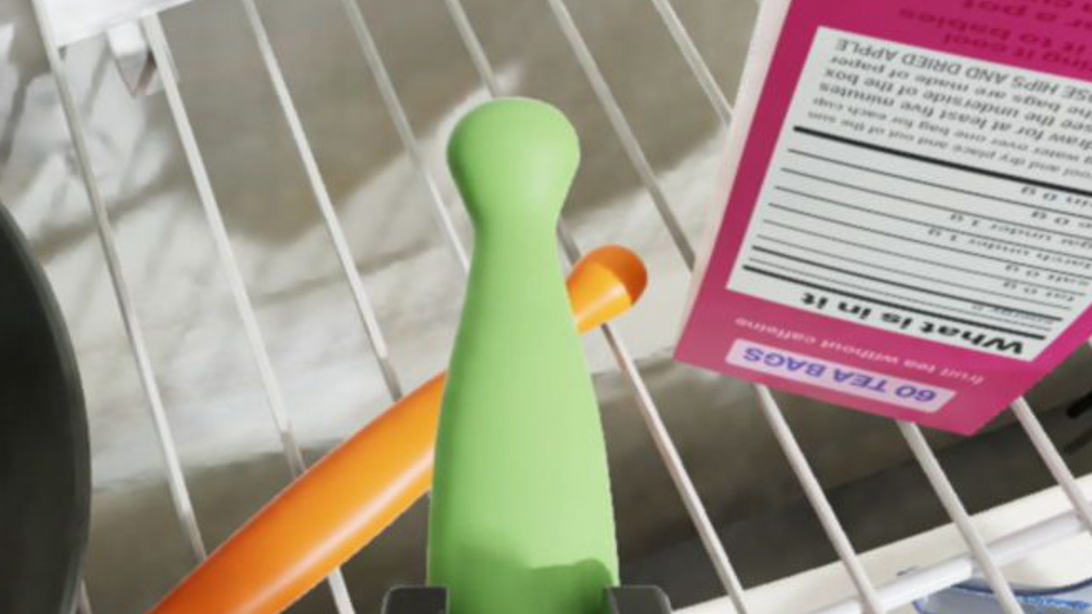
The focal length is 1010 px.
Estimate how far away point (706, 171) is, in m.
0.559
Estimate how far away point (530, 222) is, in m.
0.131
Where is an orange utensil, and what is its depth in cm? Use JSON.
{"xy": [330, 488], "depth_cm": 20.0}
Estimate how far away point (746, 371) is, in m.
0.219
